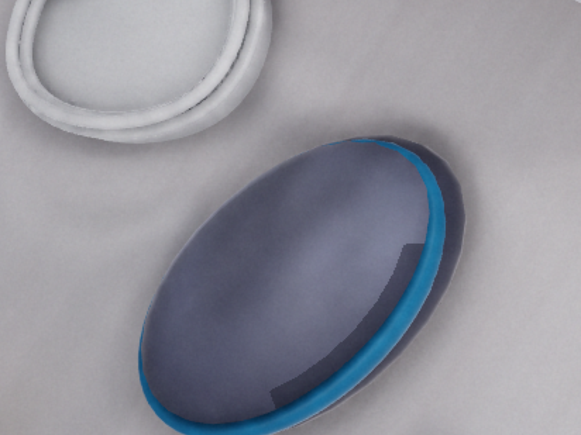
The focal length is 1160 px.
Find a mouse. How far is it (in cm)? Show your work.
Pixel: (346, 231)
Opposite edges: (160, 419), (442, 159)
Size in pixels = √((442 − 160)² + (419 − 159)²) = 384 px
Actual size ≈ 9.4 cm
Depth = focal length × actual size ÷ size in pixels = 1160 × 9.4 ÷ 384 = 28.4 cm
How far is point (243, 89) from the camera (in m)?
0.320
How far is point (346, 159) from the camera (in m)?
0.276
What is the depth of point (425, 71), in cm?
30.2
